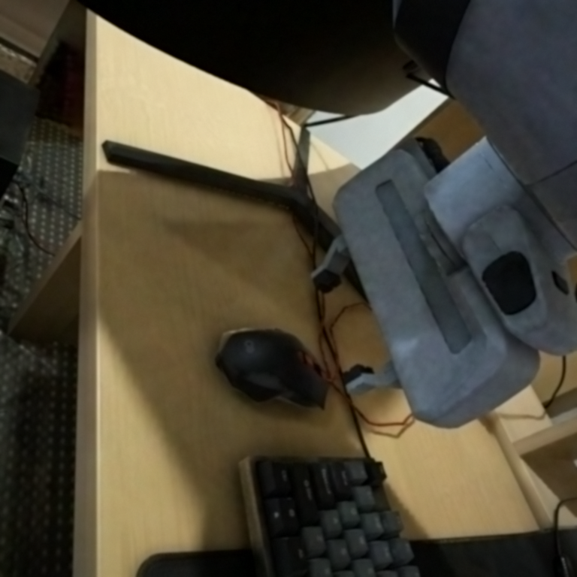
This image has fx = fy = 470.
which is nearer, the black mouse at pixel (282,361) or the red mouse cable at pixel (410,415)
Answer in a sentence.

The nearer one is the black mouse.

How far away from the viewer does the black cable at pixel (315,226) sit? Tell me briefly.

Approximately 60.4 cm.

quick q: the spot at pixel (243,214) under 100 cm from the cam? Answer yes or no.

yes

Along the viewing direction, how far away is the spot at pixel (560,63)? Tell me briefly.

Close to 15.2 cm.

For this image, determine the depth of the spot at pixel (169,548). Tell me briefly.

Maybe 26.9 cm.

Is it the spot at pixel (234,211) or the spot at pixel (53,279) that's farther from the camera? Answer in a sentence.

The spot at pixel (53,279) is deeper.

Give the depth of the spot at pixel (303,345) relative to the camera. Tell me briefly.

Close to 42.2 cm.

Estimate how far from the lens the spot at pixel (514,476) is. Tell me briefly.

Somewhere near 64.2 cm.

